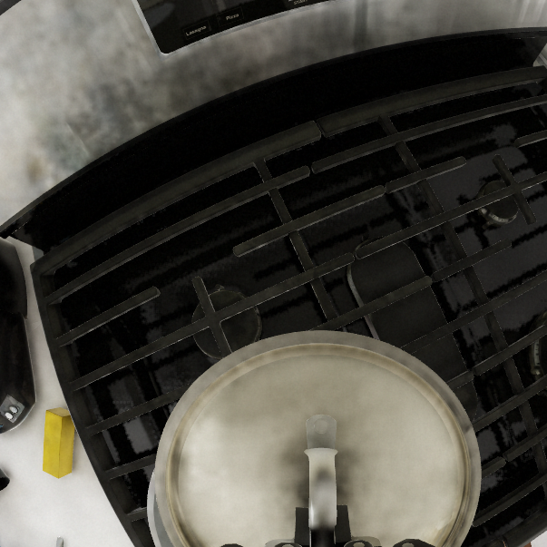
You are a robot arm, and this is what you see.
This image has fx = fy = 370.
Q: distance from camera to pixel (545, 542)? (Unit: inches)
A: 34.2 in.
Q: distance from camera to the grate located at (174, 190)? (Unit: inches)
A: 14.5 in.
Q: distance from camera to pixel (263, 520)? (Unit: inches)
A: 6.6 in.
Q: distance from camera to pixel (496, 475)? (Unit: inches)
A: 12.8 in.
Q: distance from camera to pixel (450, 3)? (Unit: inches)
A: 9.9 in.
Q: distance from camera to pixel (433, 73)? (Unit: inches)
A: 15.2 in.
